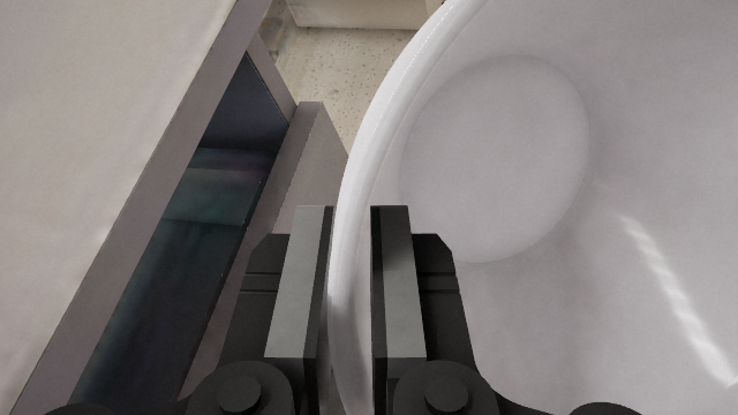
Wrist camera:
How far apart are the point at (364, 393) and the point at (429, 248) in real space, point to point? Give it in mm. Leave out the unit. 26
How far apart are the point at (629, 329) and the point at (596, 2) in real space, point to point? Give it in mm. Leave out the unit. 85
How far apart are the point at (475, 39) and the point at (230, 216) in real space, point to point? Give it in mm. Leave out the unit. 389
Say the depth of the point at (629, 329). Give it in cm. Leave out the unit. 15.3
